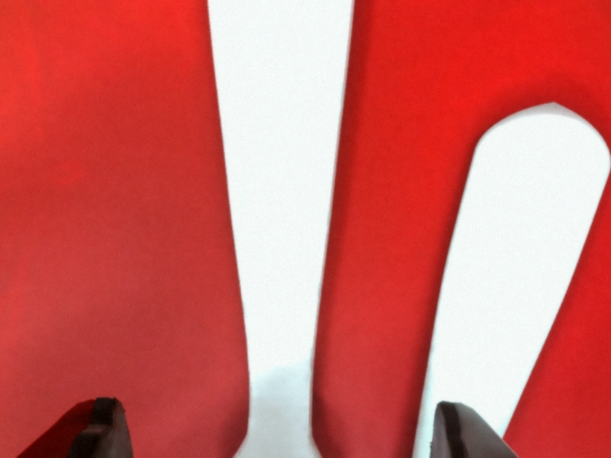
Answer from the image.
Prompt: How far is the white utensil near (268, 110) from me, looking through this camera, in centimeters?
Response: about 13.5 centimeters

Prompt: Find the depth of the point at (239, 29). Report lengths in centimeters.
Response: about 12.9 centimeters

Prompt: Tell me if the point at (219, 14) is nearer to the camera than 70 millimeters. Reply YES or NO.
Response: NO

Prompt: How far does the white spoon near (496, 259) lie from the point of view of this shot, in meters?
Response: about 0.145 meters

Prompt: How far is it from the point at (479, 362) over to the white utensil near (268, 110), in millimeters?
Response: about 58 millimeters

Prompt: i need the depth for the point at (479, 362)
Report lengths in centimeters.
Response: about 15.4 centimeters

